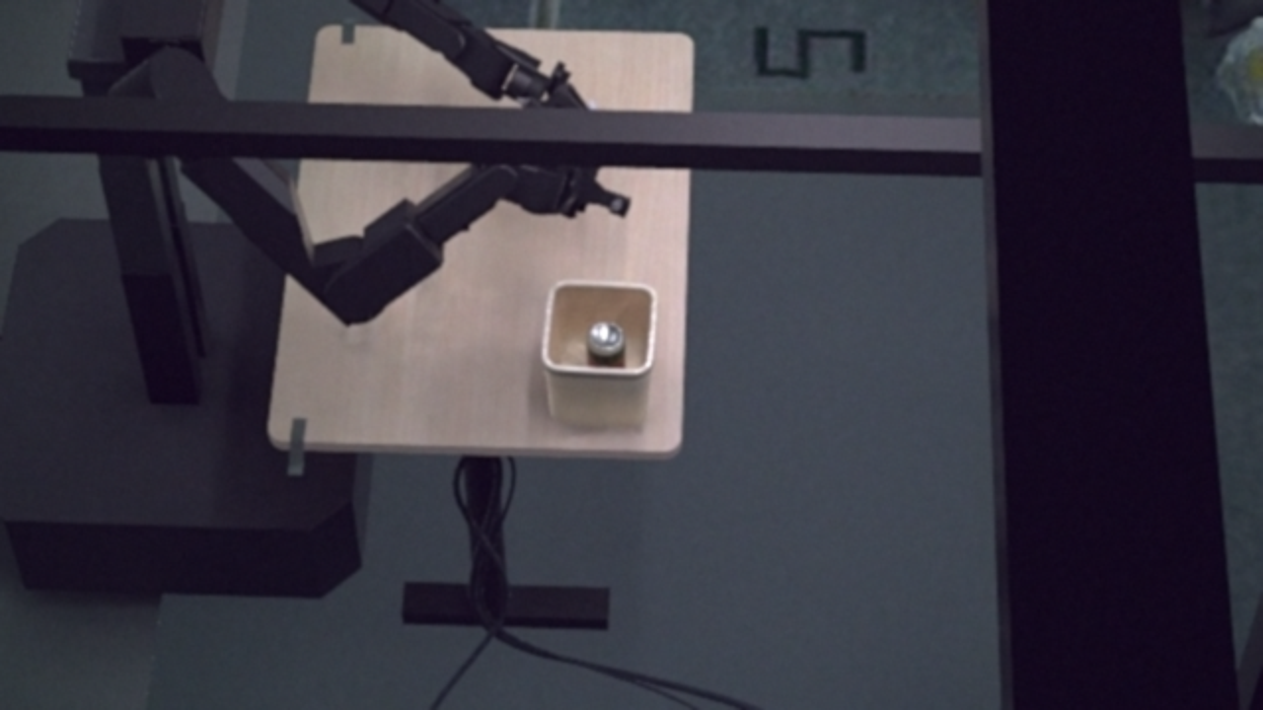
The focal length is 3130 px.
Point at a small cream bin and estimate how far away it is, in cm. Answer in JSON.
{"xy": [616, 302], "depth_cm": 454.7}
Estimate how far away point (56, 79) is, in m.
5.76
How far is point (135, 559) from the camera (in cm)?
499.6
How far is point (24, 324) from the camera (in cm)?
514.0
